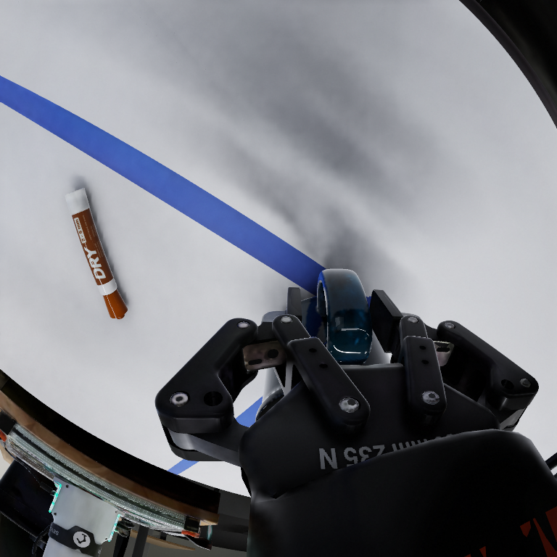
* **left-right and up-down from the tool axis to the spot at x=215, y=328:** left: 0.092 meters, then down: 0.054 meters
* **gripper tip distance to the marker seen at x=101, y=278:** 0.187 meters
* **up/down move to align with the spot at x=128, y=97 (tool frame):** up: 0.141 meters
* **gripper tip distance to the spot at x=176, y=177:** 0.137 meters
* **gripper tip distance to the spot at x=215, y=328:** 0.121 meters
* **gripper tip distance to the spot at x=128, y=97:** 0.202 meters
